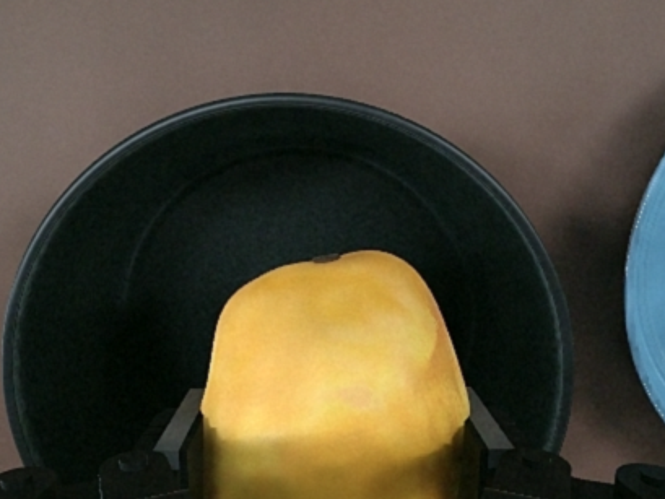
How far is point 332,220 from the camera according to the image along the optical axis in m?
0.253

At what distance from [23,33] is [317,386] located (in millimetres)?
210

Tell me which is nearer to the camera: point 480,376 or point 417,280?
point 417,280

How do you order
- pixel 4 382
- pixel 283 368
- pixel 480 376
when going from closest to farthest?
pixel 283 368 < pixel 4 382 < pixel 480 376

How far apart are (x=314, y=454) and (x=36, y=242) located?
105 millimetres

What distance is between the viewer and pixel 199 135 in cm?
19.1

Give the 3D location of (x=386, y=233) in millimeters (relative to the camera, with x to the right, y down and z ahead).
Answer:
(23, -6, 254)

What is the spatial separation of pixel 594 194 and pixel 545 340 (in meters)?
0.098

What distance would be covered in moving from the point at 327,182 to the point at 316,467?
0.507 feet

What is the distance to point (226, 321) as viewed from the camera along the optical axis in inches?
5.02

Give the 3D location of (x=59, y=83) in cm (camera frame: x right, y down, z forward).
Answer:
(-11.1, -6.7, 24.7)

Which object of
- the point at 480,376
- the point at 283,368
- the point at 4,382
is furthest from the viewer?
the point at 480,376

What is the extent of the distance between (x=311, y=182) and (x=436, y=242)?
5.9 cm

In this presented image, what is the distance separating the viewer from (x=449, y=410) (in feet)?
0.398

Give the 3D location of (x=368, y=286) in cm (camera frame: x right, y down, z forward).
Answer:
(0.7, 0.8, 12.2)

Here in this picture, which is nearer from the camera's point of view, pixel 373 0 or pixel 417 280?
pixel 417 280

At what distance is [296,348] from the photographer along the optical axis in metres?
0.116

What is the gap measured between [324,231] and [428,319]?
0.133 m

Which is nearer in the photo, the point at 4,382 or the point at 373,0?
the point at 4,382

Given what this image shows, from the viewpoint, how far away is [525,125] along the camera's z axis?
0.832 feet

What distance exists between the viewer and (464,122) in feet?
0.829

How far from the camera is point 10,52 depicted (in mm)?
245

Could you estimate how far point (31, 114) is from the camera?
248mm
